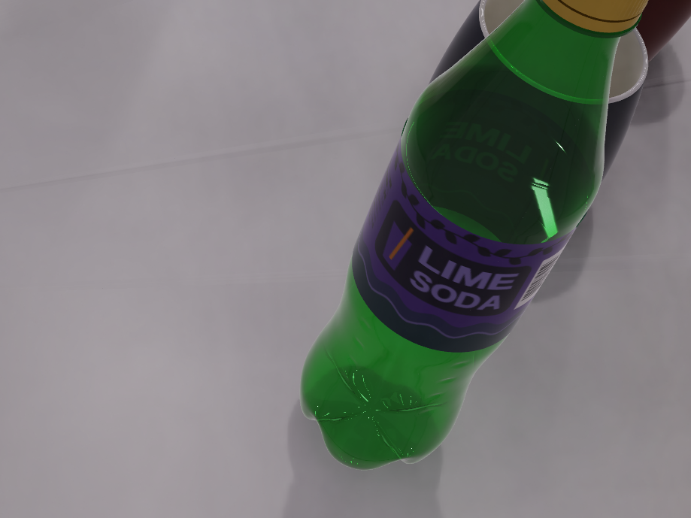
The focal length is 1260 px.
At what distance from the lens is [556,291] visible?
571 mm

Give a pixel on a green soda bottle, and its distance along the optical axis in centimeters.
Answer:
(425, 228), 37.5 centimeters

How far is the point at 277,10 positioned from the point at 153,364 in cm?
22.1

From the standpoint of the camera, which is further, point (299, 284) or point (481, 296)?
point (299, 284)

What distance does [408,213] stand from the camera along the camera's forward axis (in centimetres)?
37.8

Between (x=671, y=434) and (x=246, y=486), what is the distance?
0.619ft

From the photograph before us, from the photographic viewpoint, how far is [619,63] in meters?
0.575

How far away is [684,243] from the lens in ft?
2.003

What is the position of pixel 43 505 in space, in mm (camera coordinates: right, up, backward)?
(-107, -87, -451)

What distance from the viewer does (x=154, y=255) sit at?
0.528 m

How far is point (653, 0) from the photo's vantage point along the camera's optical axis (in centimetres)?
62.6

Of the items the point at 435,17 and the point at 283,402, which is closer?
the point at 283,402

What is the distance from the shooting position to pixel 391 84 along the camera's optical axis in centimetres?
62.6

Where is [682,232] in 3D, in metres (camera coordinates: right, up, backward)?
(0.165, 0.013, -0.615)

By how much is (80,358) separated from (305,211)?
12.6cm

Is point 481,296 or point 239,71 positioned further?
point 239,71

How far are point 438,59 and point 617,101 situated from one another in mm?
142

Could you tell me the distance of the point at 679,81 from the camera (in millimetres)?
685
